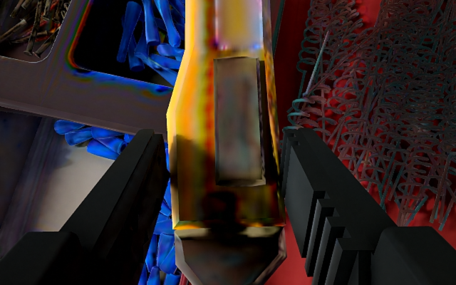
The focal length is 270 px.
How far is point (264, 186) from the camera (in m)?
0.07
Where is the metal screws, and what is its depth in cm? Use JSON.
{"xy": [45, 18], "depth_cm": 17.4}
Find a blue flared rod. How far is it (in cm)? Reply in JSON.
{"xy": [130, 16], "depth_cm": 16.4}
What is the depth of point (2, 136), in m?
0.15
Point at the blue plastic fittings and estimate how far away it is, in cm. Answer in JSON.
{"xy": [167, 72], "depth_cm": 16.8}
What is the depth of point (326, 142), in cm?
16.1
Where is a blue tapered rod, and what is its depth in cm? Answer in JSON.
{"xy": [173, 63], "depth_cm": 16.8}
